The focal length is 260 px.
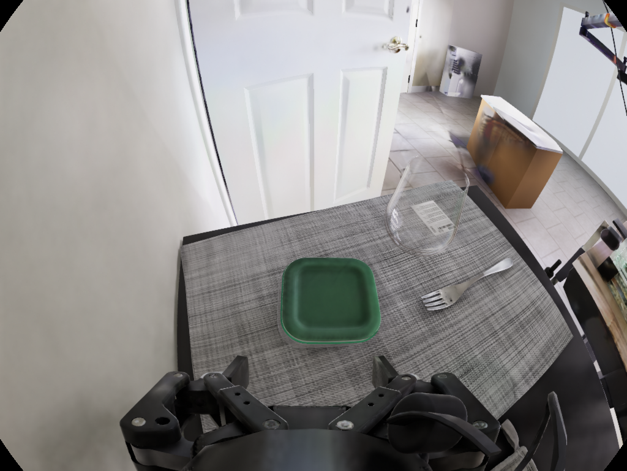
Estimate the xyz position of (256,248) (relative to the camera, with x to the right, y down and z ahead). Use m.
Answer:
(-0.071, 0.016, 0.314)

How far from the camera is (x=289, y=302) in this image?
0.723 ft

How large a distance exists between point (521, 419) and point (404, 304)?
0.200 m

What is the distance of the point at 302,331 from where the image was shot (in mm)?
203

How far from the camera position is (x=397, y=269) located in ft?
0.958

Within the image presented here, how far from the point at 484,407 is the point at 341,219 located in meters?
0.289

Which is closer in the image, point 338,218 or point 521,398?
point 521,398

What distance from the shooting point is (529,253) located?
11.81 inches

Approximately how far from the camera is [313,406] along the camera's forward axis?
0.309ft

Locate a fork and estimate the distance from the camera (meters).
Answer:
[451,292], 0.263 meters

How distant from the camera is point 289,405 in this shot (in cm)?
19.6

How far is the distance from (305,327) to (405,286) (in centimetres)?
13.2

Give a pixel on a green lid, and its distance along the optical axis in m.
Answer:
(310, 298), 0.227 m

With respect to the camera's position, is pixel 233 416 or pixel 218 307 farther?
pixel 218 307

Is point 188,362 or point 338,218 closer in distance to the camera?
point 188,362

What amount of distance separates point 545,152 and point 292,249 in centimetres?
173.0

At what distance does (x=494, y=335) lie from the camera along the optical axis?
8.92 inches

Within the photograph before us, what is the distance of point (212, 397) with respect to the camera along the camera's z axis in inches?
4.20

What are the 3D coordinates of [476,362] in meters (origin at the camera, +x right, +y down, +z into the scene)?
(0.172, 0.133, 0.211)

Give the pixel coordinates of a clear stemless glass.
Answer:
(430,197)
